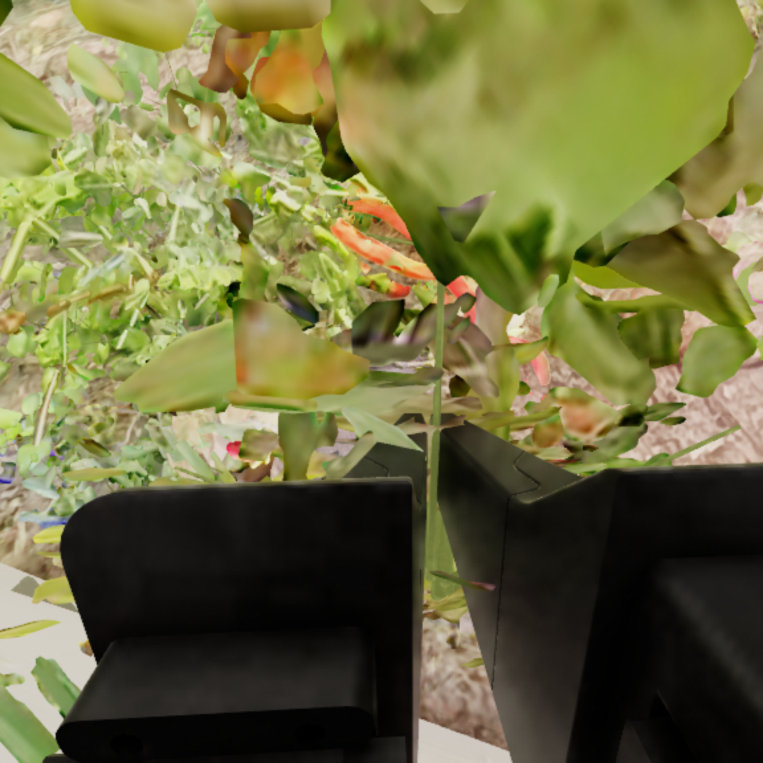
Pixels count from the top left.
Is the orange-red pepper at (380, 252) inside 20cm of the manipulator's finger tips? True or false?
false
